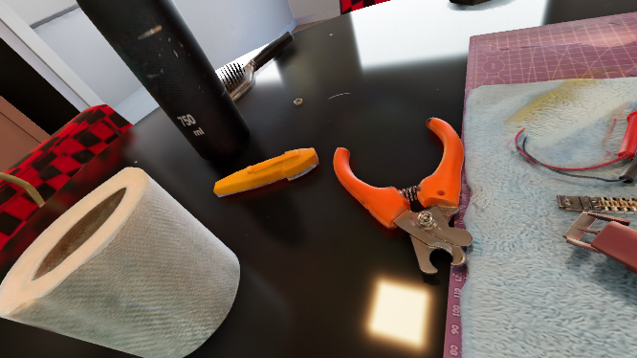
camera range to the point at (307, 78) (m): 0.418
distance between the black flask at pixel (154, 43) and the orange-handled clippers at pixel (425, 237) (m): 0.270
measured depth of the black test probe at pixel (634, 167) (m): 0.163
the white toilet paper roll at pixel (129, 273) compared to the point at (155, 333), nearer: white toilet paper roll at pixel (129, 273)
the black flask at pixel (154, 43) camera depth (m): 0.248
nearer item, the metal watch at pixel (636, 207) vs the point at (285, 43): metal watch at pixel (636, 207)
